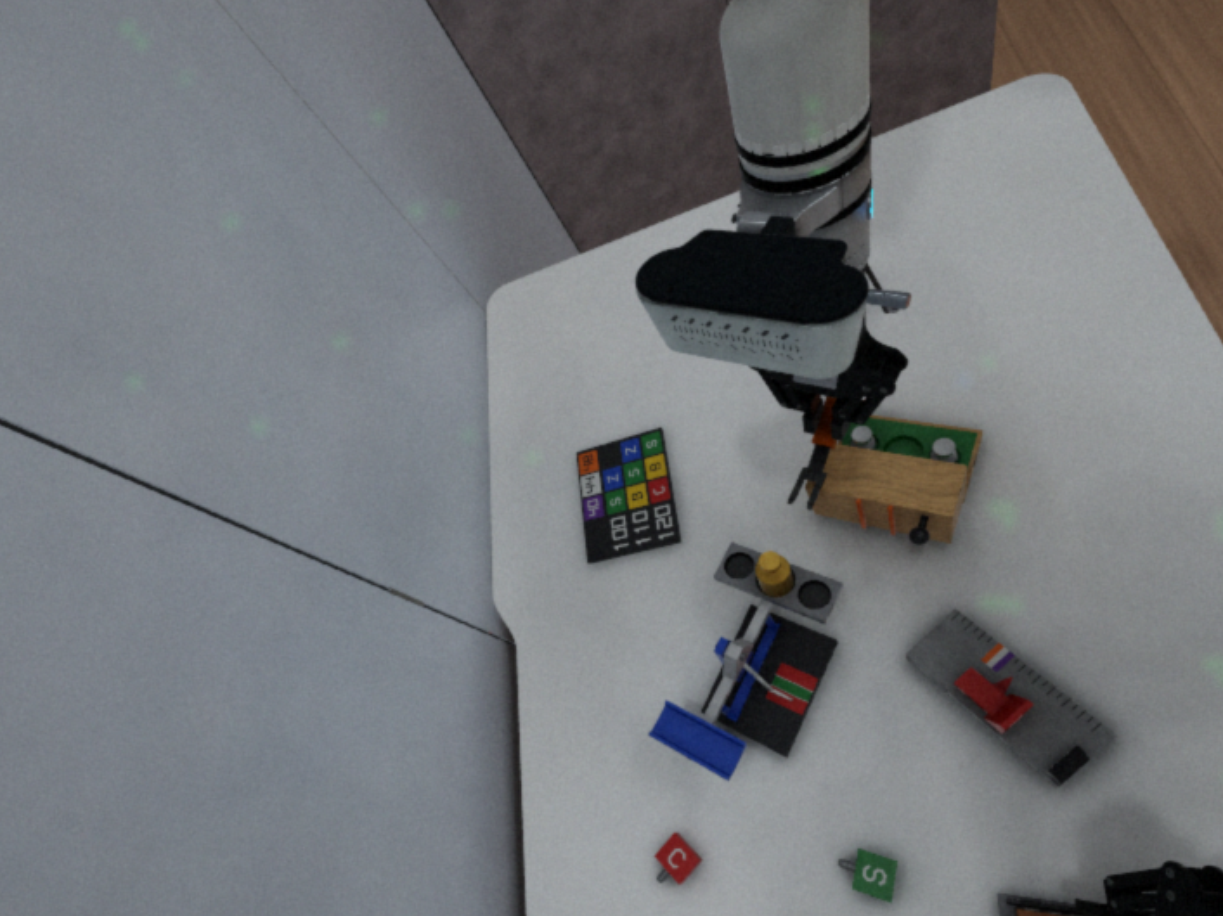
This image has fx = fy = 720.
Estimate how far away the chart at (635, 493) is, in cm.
70.4
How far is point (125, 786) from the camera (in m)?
0.35
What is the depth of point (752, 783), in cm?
54.5
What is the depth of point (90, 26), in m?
0.43
